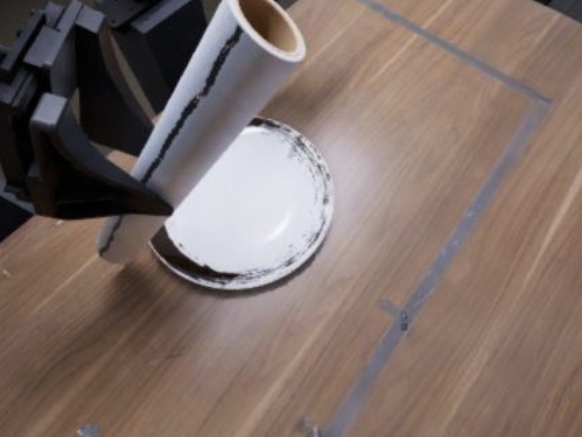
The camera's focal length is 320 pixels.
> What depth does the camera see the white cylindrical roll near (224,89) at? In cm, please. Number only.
16.6
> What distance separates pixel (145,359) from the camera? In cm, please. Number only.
37.4
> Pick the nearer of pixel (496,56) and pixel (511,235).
pixel (511,235)
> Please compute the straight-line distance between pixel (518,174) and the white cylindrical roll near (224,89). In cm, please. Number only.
48.7
